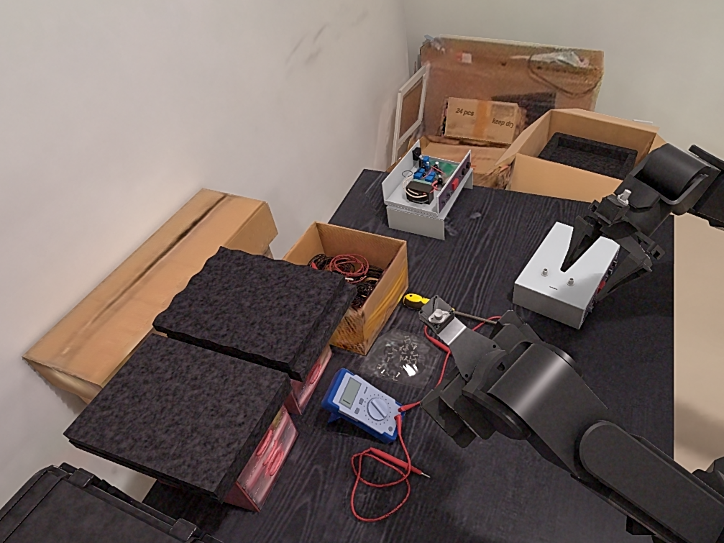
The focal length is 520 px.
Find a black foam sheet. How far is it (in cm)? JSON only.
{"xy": [162, 406], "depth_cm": 73.4}
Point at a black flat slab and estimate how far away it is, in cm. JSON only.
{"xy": [281, 402], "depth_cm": 76.3}
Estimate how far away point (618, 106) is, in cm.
233.5
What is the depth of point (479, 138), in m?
2.224
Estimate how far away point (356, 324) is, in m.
0.923
